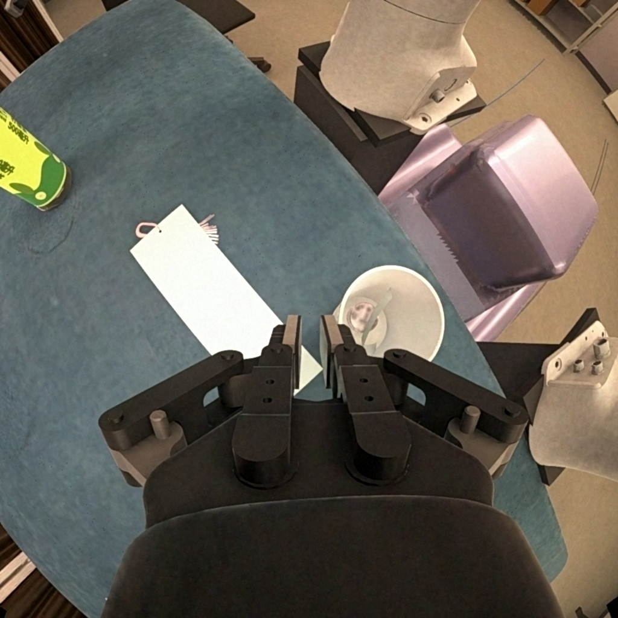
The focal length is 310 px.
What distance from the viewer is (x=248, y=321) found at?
0.904 ft

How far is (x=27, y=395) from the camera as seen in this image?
9.52 inches

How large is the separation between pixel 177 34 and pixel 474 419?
538 mm

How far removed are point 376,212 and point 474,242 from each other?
21.3 cm

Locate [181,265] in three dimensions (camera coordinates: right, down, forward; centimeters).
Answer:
(-12.0, -4.1, 27.1)

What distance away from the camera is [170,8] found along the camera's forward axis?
29.2cm

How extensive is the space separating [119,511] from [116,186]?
36.0 centimetres

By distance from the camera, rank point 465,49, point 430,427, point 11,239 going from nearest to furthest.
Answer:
1. point 430,427
2. point 465,49
3. point 11,239

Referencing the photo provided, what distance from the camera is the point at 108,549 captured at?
237 millimetres

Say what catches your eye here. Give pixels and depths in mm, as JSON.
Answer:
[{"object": "paper tag", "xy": [244, 329], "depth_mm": 275}]

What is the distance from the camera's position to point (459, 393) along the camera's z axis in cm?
8.6

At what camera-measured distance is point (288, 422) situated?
0.216 feet

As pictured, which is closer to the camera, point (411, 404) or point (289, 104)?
point (411, 404)

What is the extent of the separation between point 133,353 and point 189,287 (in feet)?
0.286

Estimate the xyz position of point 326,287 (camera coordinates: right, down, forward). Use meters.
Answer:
(0.016, -0.020, 0.286)

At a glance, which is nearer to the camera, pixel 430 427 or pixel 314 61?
pixel 430 427

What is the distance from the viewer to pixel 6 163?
0.515ft

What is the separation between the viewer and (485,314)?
68.1 cm
